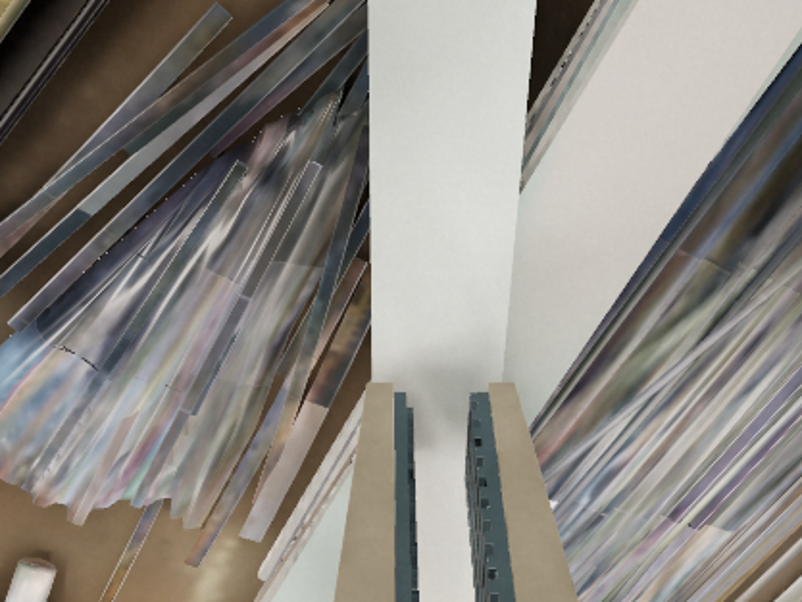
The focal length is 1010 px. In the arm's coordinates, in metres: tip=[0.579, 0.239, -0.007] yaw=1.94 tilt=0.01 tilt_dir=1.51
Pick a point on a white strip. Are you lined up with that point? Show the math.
White strip: at (737, 2)
Going straight down, the gripper lands at: (437, 408)
Offset right in the picture: about 0.037 m
Offset up in the picture: about 0.067 m
Picture right, in the arm's axes = (cos(yaw), sin(yaw)) = (cos(1.94), sin(1.94)) = (-0.361, 0.933)
Picture up, in the arm's axes = (-sin(yaw), cos(yaw)) = (-0.933, -0.361)
Move = offset right * picture right + offset up * picture up = 0.037 * (-0.361, 0.933) + 0.067 * (-0.933, -0.361) = (-0.076, 0.010) m
Goal = tip + move = (0.579, 0.239) + (-0.076, 0.010) = (0.503, 0.249) m
Length of the move = sqrt((-0.076)^2 + 0.010^2) = 0.077 m
Lined up (within 0.02 m)? 0.077 >= 0.02, so no
